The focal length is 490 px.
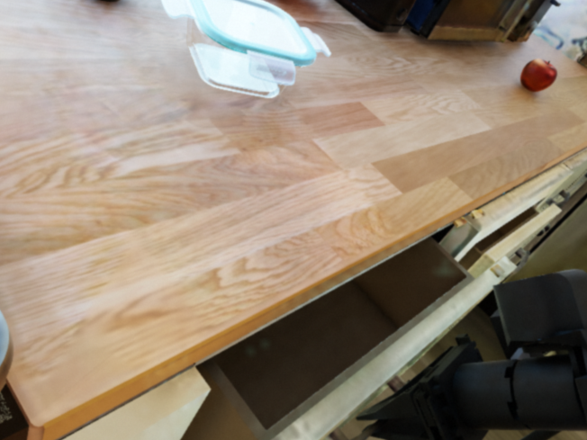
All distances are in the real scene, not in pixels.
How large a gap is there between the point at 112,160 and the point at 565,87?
1.231 meters

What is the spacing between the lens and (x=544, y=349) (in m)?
0.380

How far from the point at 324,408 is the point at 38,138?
27.8cm

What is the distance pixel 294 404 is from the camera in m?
0.512

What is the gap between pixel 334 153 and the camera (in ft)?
1.713

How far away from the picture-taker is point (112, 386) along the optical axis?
25.6 centimetres

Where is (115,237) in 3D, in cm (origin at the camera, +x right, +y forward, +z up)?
(-11.6, 32.6, -1.1)

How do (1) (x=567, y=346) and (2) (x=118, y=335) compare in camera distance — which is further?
(1) (x=567, y=346)

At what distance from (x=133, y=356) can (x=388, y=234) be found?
26.2cm

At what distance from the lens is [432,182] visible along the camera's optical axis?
0.568 metres

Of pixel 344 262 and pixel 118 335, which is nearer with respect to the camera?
pixel 118 335

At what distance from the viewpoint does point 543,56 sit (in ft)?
4.660

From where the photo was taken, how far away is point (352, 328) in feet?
2.038

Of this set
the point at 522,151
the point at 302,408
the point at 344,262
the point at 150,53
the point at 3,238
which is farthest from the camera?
the point at 522,151

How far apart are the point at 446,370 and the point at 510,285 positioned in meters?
0.099

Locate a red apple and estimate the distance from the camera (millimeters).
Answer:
[540, 73], 1018 millimeters

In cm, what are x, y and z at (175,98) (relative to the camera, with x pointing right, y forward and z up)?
(-11.2, 47.2, 11.5)

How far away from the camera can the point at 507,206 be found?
2.216 feet
